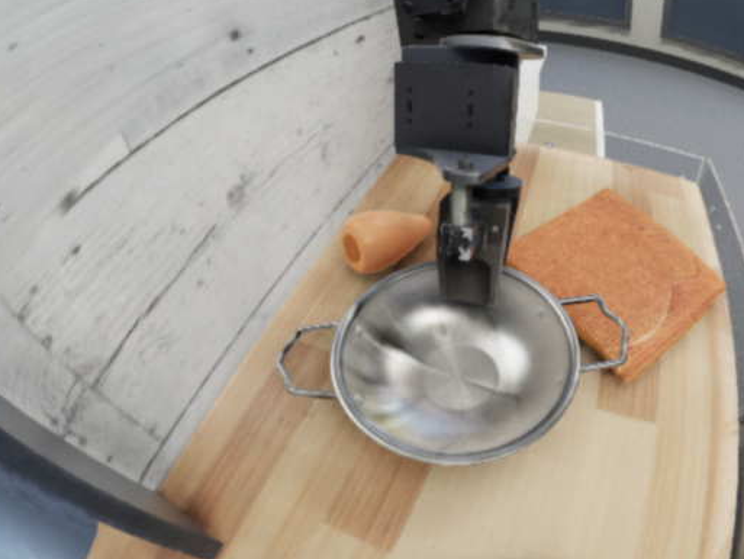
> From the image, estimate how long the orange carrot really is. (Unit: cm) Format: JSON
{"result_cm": 4.4}
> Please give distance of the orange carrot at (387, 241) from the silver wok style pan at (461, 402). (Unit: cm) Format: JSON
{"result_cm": 8.9}
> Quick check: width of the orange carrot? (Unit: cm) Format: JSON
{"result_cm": 3.0}
